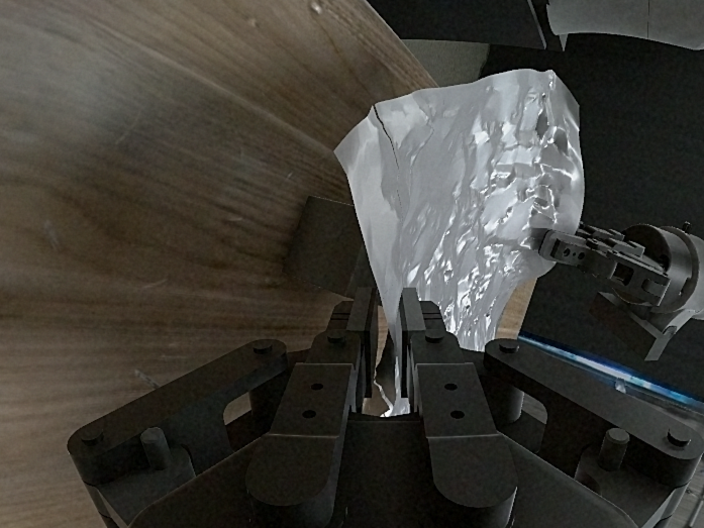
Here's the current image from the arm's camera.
- lens-to-point [561, 99] distance: 28.6 cm
- lens-to-point [178, 361] distance: 23.9 cm
- point [468, 340] z-depth: 27.9 cm
- point-to-point distance point [178, 361]–point [175, 114]: 13.3 cm
- camera-nearest of point [175, 114] and point [224, 517]: Point [224, 517]
